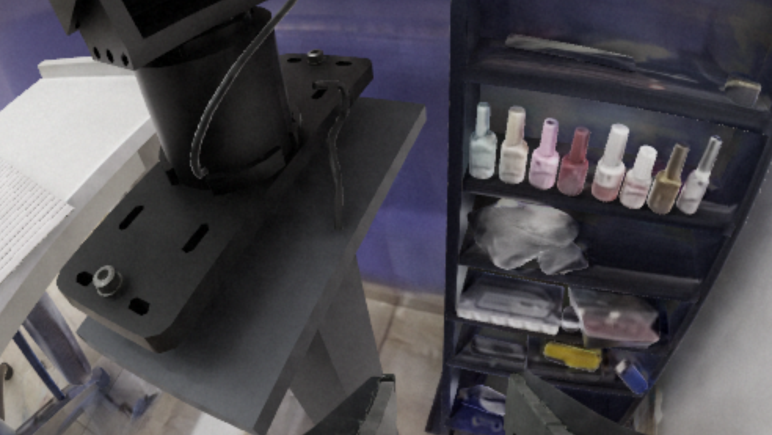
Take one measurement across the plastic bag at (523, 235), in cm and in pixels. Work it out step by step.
Actual span ≈ 11.7 cm
Edge pixels: (472, 229), (574, 242)
Span in the image = √((574 - 472)² + (242 - 229)²) = 103 px
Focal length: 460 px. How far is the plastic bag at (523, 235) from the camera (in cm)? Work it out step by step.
Depth = focal length × actual span / span in the image = 460 × 11.7 / 103 = 52.3 cm
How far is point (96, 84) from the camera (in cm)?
38.3
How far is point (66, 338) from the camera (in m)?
0.562
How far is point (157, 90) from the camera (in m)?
0.145
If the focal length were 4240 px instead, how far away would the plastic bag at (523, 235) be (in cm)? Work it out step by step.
Depth = focal length × actual span / span in the image = 4240 × 11.7 / 103 = 481.6 cm
